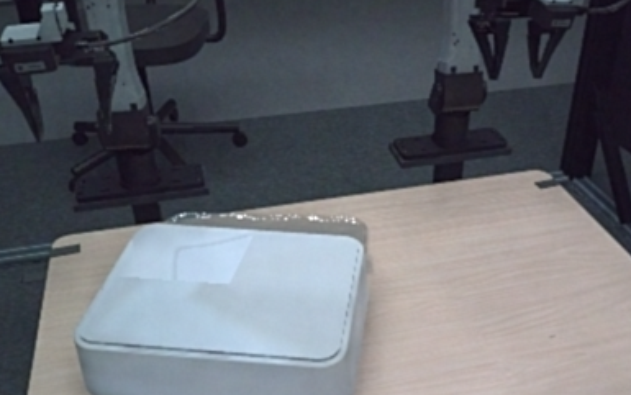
Question: What depth would a depth sensor at the camera report for pixel [90, 292]? Tell me briefly.
Answer: The camera is 0.95m from pixel [90, 292].

Question: So how far away from us is pixel [404, 159] in this picture? Tell me briefly.
Answer: That's 1.22m.

Question: What is the true 3D distance from pixel [405, 184] to pixel [90, 292]? Tell me briefly.
Answer: About 1.54m.

